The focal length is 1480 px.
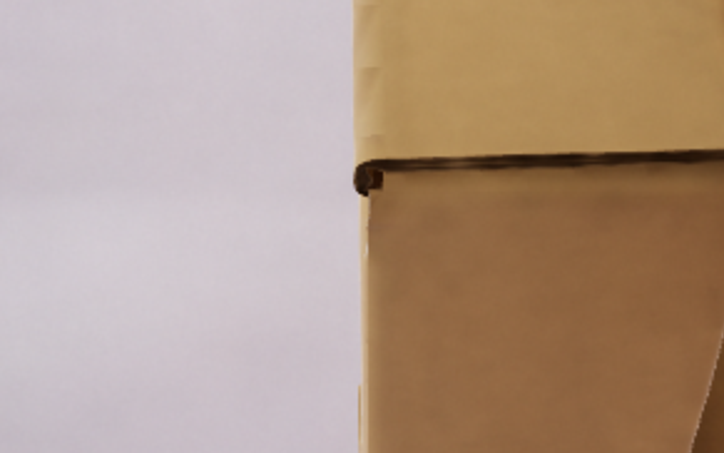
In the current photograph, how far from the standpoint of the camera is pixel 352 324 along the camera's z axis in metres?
0.587

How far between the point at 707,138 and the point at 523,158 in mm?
14

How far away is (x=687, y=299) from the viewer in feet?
0.388

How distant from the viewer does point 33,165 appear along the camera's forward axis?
1.980 feet

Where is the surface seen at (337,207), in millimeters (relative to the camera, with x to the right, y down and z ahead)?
(-10, -7, 599)

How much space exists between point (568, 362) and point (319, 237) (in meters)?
0.473

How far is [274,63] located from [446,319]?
1.645 feet

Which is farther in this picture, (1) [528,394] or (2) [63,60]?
(2) [63,60]

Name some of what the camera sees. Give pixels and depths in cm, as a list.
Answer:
- brown cardboard box [493, 215]: 11.1 cm

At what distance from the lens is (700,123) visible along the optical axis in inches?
4.32

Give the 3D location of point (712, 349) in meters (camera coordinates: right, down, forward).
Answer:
(0.030, 0.010, 0.123)

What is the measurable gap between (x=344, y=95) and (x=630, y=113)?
502 mm

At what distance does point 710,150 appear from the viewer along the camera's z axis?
108 millimetres

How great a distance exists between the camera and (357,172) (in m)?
0.110

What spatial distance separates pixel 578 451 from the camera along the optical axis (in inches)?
5.27

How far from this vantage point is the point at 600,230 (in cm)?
11.2
